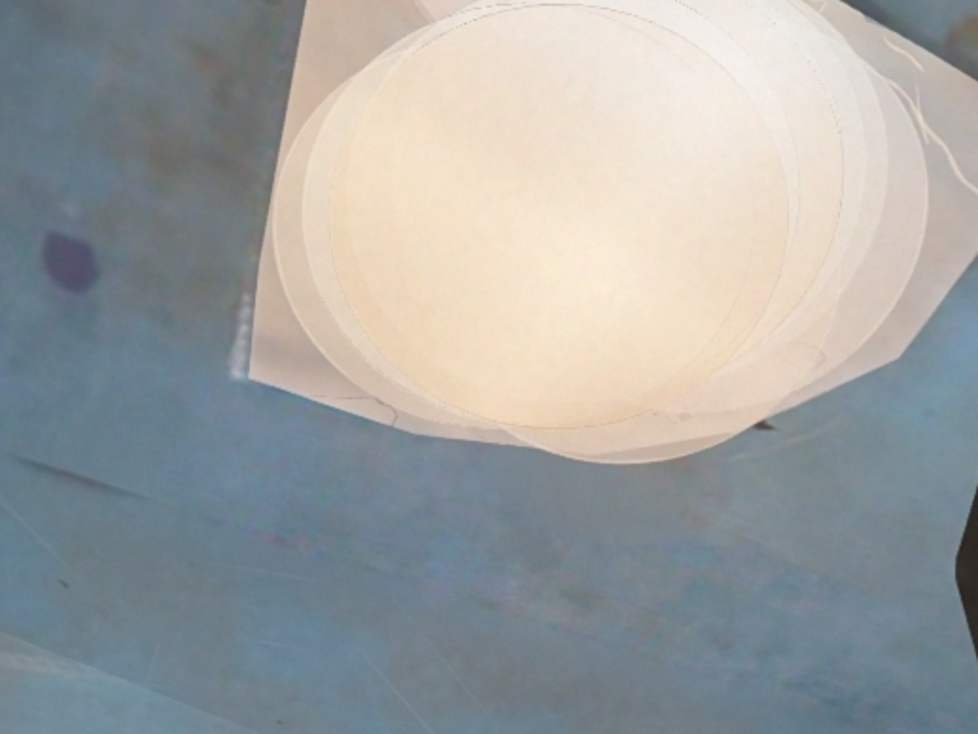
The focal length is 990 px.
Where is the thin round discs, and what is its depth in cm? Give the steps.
Location: (604, 163)
Edges: (329, 217), (788, 217)
Size in the image = 788 - 329 = 459 px
True size ~ 6.7 cm
Depth = focal length * true size / size in the image = 990 * 6.7 / 459 = 14.5 cm
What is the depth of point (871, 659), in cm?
21.3
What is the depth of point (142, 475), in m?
0.188
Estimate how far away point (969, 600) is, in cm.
8.1
